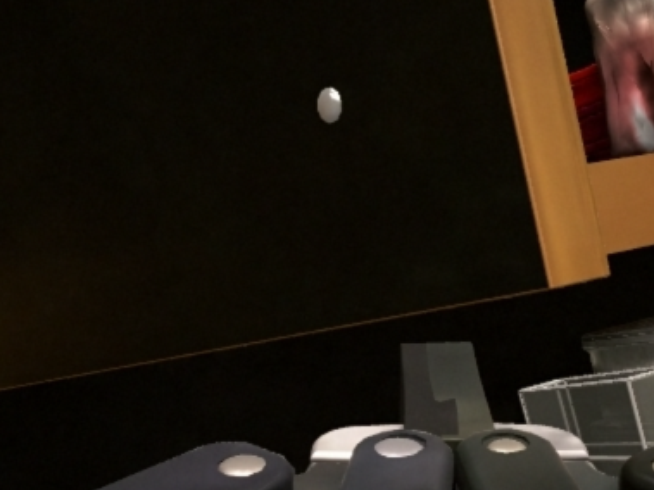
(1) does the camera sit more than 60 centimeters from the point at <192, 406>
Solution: Yes.
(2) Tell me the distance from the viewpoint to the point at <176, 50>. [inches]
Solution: 12.1 inches.
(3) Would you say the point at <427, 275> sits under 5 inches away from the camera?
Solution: No.
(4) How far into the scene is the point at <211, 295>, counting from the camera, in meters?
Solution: 0.310 meters.
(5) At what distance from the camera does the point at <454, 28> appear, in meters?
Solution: 0.236 meters.
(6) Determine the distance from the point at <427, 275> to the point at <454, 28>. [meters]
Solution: 0.051 meters.
